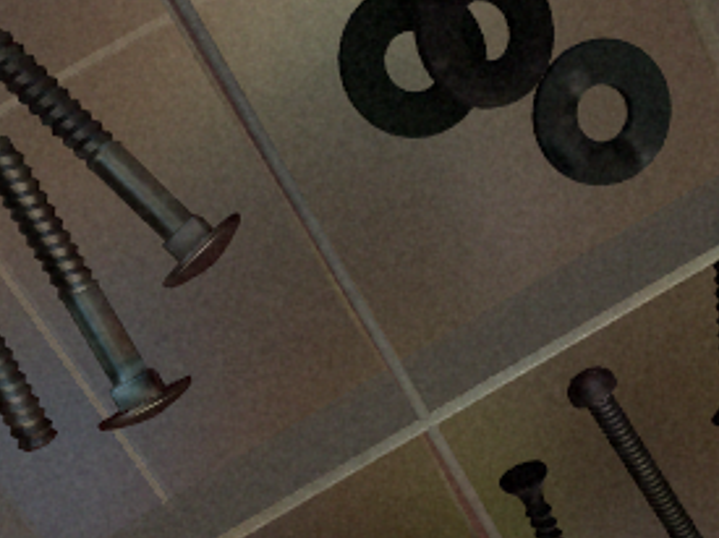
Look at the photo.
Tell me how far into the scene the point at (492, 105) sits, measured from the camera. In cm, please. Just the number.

10.9

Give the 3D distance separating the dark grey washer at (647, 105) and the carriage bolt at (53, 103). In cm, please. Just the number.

6.4

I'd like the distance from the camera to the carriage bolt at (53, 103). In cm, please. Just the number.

10.5

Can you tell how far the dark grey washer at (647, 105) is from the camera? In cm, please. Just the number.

11.3

